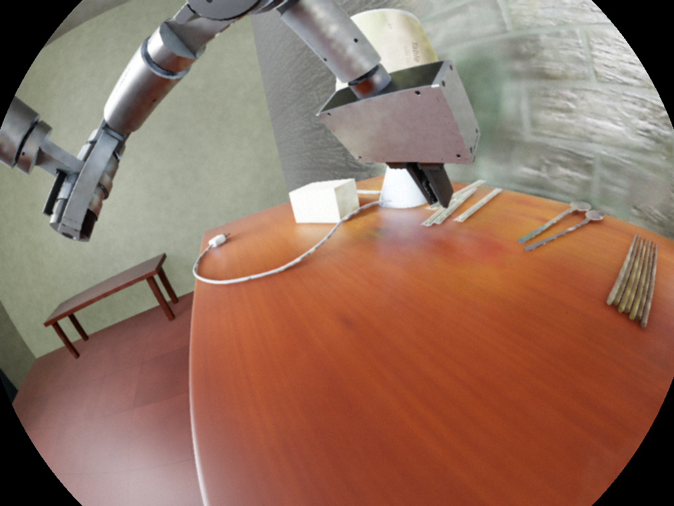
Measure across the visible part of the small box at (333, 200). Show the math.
Physical span: about 12.2 cm
Endpoints: (292, 206), (357, 198)
Apparent span = sqrt((357 - 292)^2 + (206 - 198)^2) = 65 px
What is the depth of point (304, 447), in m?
0.102
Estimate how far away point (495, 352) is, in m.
0.129
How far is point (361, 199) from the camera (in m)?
0.529
